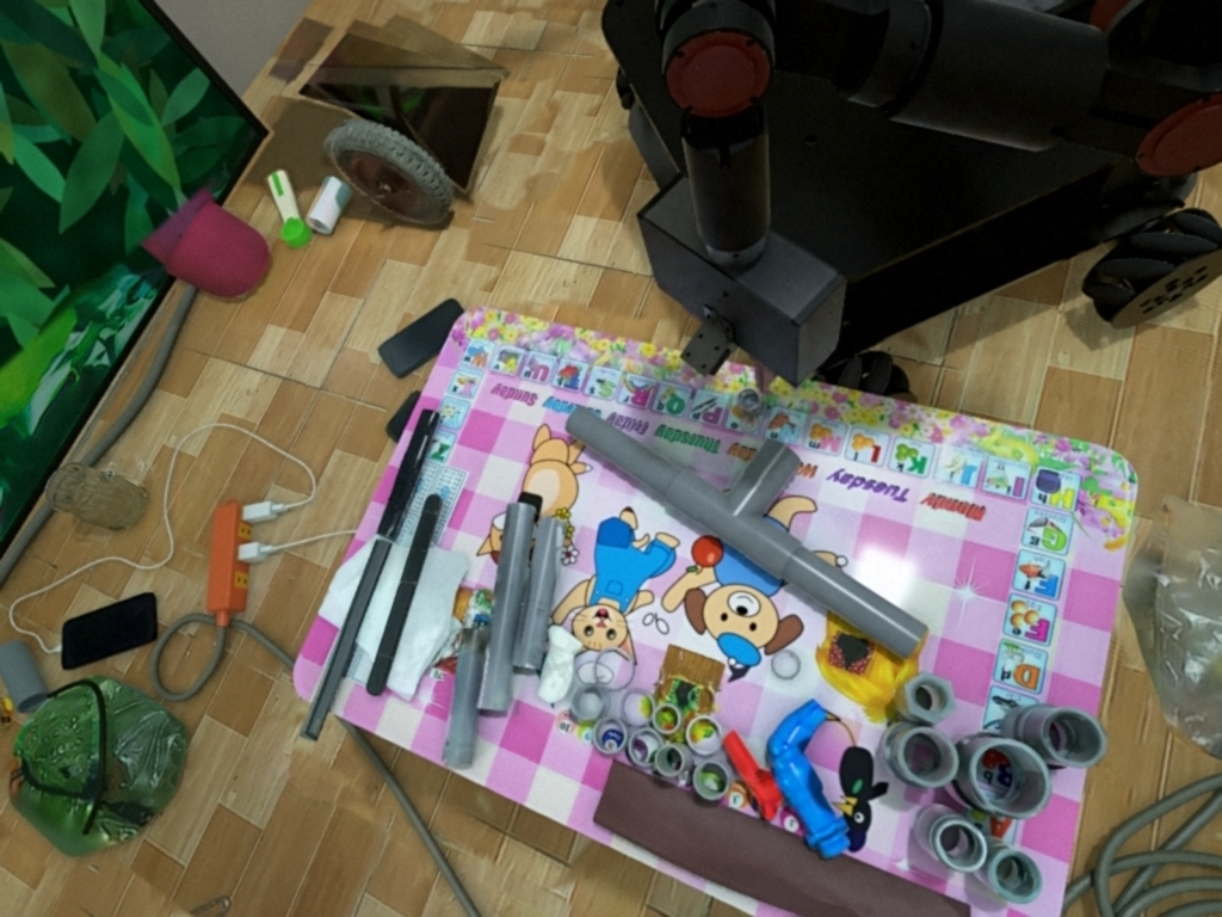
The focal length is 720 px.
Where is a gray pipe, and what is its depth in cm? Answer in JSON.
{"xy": [553, 539], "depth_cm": 66.1}
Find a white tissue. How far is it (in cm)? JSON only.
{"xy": [437, 573], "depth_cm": 70.0}
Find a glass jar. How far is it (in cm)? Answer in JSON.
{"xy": [121, 509], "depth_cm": 119.1}
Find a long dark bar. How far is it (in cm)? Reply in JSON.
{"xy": [313, 734], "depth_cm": 66.5}
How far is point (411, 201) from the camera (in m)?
1.273
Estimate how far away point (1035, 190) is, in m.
0.716
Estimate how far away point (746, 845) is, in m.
0.559
